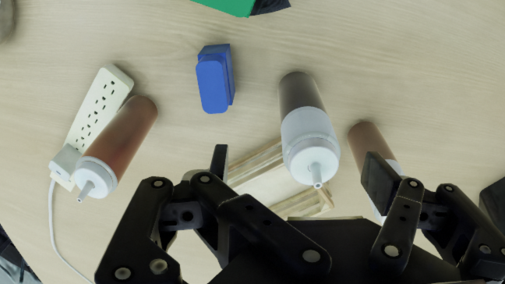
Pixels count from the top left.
- the blue toy block located at (x=219, y=100) distance along gripper axis: 14 cm
- the squeeze bottle located at (x=311, y=112) from gripper fingertips: 8 cm
- measured fingertip distance to the spot at pixel (x=176, y=133): 26 cm
- remaining fingertip advance to the spot at pixel (x=256, y=129): 20 cm
- lateral correction for the blue toy block located at (x=219, y=100): left
- the spot at pixel (x=256, y=129) L/R of the gripper: left
